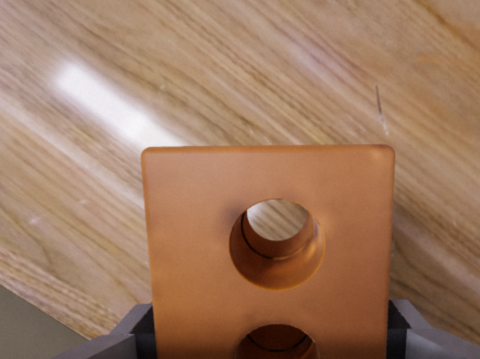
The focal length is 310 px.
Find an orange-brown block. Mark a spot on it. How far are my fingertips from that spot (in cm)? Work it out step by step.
Where the fingertips would meet: pixel (273, 322), depth ≈ 9.2 cm
Orange-brown block: pixel (235, 332), depth ≈ 7.0 cm
Ahead = object depth - fingertip depth = 7.0 - 9.2 = -2.2 cm
Right of the fingertips ≈ -0.8 cm
Down from the fingertips ≈ -0.6 cm
Straight-line distance = √(ahead² + right² + down²) = √((-2.2)² + (-0.8)² + (-0.6)²) = 2.4 cm
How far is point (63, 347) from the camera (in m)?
1.12
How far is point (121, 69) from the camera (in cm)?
21.8
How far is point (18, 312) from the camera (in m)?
1.09
